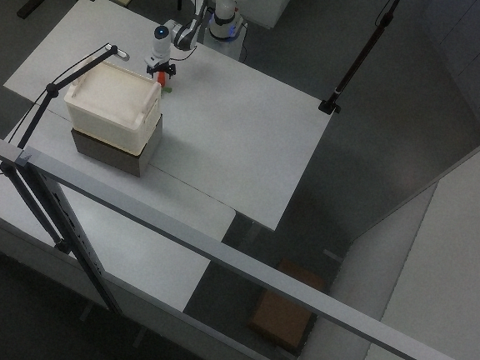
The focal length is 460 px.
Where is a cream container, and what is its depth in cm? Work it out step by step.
Position in the image: (112, 106)
Edges: (70, 86), (156, 123)
Apparent span = √((156 - 70)² + (123 - 86)²) = 94 px
Actual span ≈ 41.7 cm
Distance from the camera = focal length · actual span / apparent span = 460 · 41.7 / 94 = 204.1 cm
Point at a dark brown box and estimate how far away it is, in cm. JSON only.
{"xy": [122, 157], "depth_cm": 214.9}
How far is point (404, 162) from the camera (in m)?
3.23
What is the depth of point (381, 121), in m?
3.36
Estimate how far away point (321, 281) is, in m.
2.65
